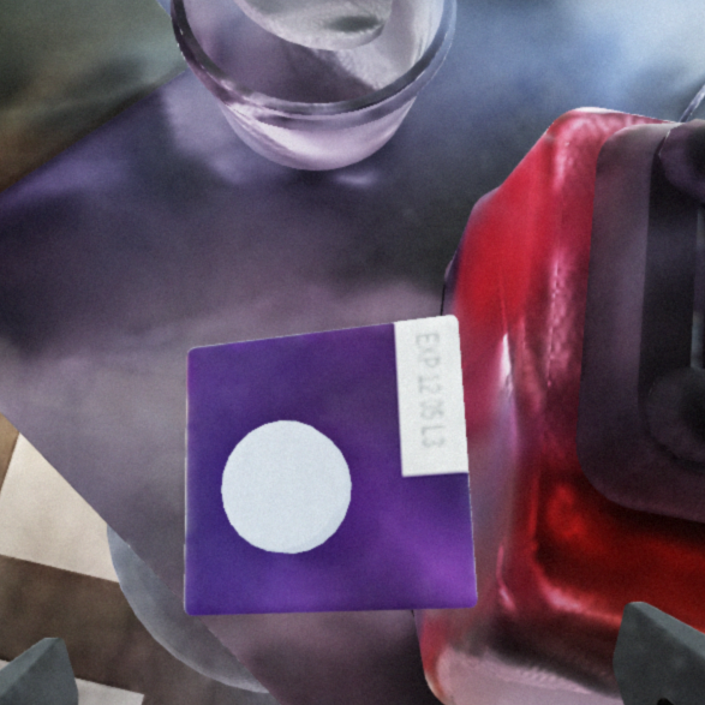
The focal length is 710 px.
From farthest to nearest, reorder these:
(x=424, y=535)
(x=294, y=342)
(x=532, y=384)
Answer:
(x=532, y=384) > (x=294, y=342) > (x=424, y=535)

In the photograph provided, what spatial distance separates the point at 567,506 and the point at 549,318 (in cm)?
5.9

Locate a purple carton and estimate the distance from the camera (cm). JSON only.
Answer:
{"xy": [374, 395], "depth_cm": 18.3}

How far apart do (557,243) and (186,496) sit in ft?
0.463

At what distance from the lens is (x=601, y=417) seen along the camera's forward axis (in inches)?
8.31

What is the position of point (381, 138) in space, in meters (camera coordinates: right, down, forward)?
(0.016, -0.119, 0.429)

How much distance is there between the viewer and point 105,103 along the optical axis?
43.9 cm

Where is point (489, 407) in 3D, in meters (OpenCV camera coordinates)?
(0.049, 0.021, 0.256)

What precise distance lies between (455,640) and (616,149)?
0.173 meters

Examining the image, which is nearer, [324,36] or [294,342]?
[294,342]

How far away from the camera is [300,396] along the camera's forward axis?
0.615 feet

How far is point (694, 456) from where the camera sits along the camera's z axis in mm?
197

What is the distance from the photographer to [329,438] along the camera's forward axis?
0.182 meters

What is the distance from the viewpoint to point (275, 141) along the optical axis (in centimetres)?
40.7

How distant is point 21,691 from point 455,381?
120mm

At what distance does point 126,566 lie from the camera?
0.557 metres

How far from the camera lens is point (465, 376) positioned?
29.2 cm

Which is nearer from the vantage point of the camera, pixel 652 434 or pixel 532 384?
pixel 652 434
